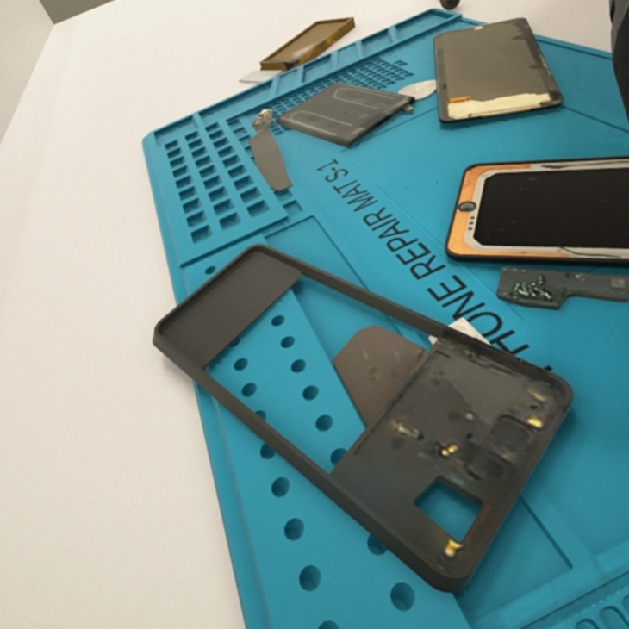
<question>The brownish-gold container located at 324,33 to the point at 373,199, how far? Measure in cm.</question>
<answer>approx 31 centimetres</answer>
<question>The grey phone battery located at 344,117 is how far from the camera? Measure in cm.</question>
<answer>I'd estimate 31 centimetres.</answer>
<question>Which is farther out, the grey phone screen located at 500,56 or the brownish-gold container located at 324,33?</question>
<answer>The farther one is the brownish-gold container.</answer>
